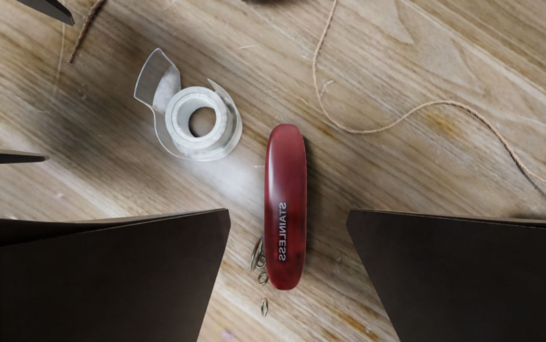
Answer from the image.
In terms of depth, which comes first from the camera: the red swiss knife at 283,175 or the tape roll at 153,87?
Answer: red swiss knife
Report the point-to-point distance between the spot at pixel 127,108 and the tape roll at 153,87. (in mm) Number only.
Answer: 29
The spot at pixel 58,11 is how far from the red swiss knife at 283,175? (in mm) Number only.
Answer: 145
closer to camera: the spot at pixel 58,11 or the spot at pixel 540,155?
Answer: spot at pixel 58,11
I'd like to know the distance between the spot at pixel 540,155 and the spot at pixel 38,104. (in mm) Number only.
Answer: 413
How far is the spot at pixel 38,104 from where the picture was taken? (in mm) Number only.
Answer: 150
